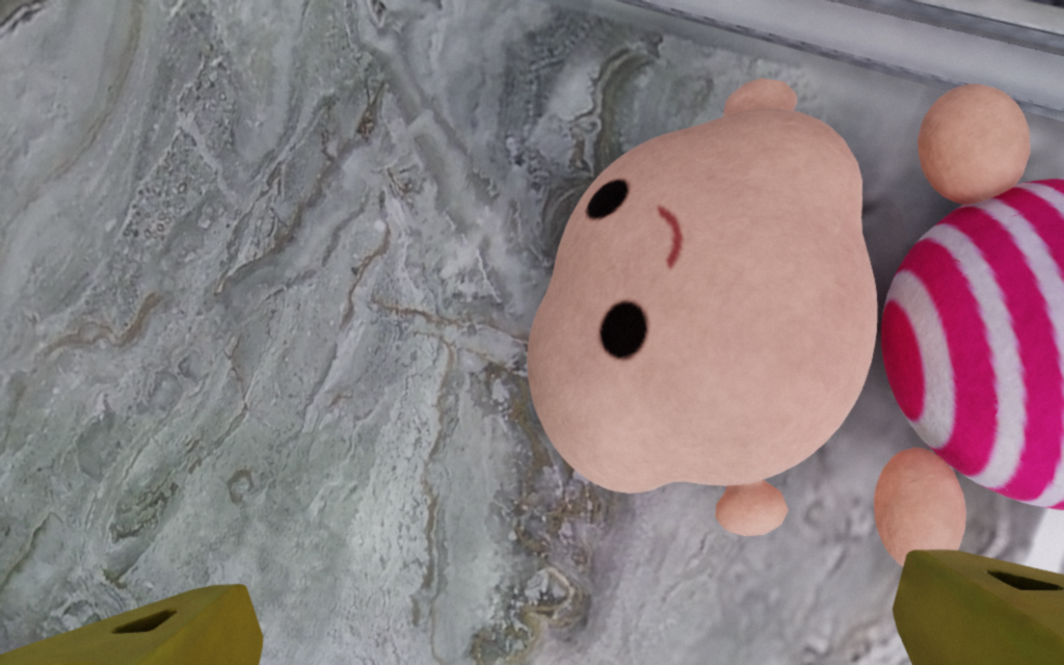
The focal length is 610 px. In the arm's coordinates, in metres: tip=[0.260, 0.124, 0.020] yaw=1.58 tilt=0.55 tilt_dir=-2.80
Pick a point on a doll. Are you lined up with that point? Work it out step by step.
Doll: at (680, 300)
Where the gripper would land: (620, 491)
Error right in the image ≈ 0.019 m
Error up in the image ≈ 0.046 m
Image right, in the arm's axes = (cos(yaw), sin(yaw)) = (cos(1.58), sin(1.58)) = (-0.009, 1.000)
Image up, in the arm's axes = (-sin(yaw), cos(yaw)) = (-1.000, -0.009)
Move = error right × image right + error up × image up = 0.019 × (-0.009, 1.000) + 0.046 × (-1.000, -0.009) = (-0.046, 0.019) m
Goal = tip + move = (0.260, 0.124) + (-0.046, 0.019) = (0.214, 0.143) m
Length of the move = √((-0.046)² + 0.019²) = 0.050 m
Lined up (within 0.02 m)? 0.050 ≥ 0.02, so no
